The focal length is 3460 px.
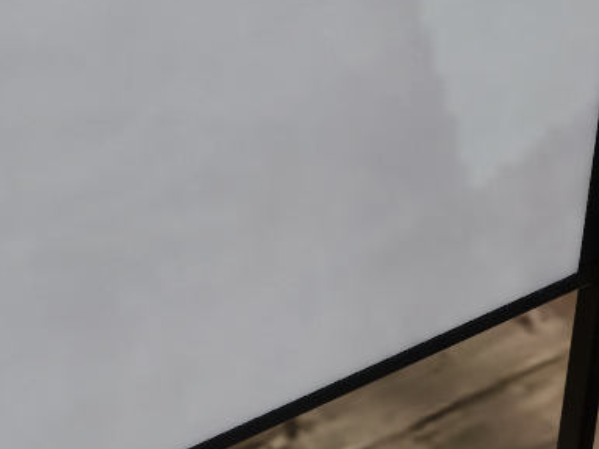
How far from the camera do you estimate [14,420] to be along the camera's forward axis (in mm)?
2851

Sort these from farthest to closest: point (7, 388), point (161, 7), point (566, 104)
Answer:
1. point (566, 104)
2. point (7, 388)
3. point (161, 7)

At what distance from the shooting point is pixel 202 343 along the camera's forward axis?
9.617ft

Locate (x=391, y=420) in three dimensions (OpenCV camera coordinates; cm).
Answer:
(11.2, 23.6, 418.1)

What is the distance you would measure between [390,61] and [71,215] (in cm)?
30.4

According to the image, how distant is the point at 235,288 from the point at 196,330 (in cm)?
4.9

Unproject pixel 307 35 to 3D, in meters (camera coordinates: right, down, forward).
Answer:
(0.006, -0.151, 2.755)

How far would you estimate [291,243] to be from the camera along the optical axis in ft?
9.562

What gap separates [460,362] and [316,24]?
1547 mm

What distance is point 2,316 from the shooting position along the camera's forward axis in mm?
2759

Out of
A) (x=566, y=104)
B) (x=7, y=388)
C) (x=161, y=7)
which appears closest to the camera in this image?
(x=161, y=7)

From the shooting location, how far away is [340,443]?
13.615ft

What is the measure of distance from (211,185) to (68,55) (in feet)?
0.791

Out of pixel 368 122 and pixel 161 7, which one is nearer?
pixel 161 7

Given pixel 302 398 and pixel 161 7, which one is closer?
pixel 161 7

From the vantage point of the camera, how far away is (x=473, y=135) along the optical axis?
2965 mm

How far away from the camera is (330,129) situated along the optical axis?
2848 millimetres

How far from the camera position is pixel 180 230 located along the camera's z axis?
2819mm

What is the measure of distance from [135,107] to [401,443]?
152.6 cm

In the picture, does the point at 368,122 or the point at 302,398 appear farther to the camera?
the point at 302,398

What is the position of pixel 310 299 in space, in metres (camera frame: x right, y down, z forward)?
(0.009, 0.065, 2.980)

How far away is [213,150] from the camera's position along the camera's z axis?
277.9cm

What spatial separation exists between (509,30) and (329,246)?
0.786 feet
